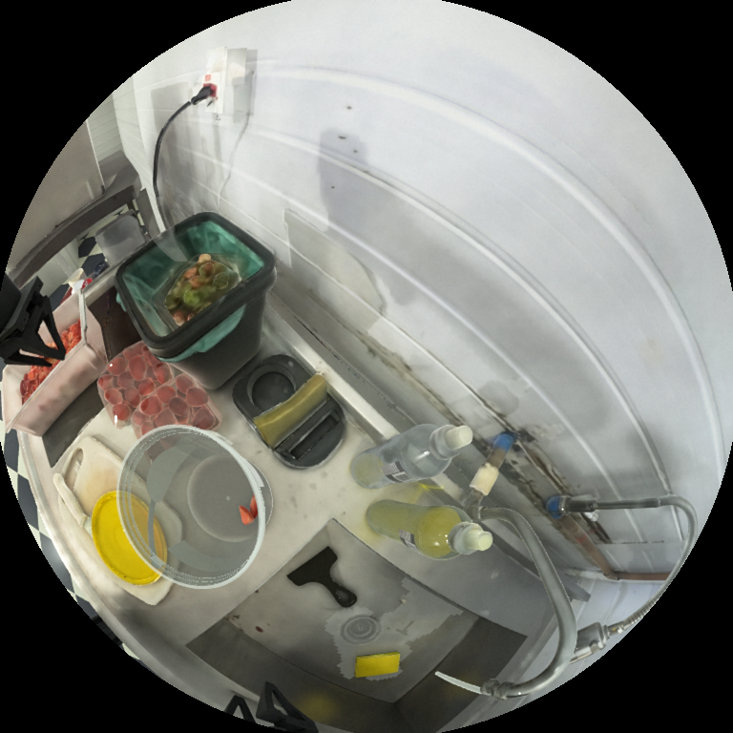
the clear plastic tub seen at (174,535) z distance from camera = 8.1 in
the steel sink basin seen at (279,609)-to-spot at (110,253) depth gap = 2.4 in
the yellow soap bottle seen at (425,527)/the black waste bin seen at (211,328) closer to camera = the yellow soap bottle
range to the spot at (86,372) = 10.7 in
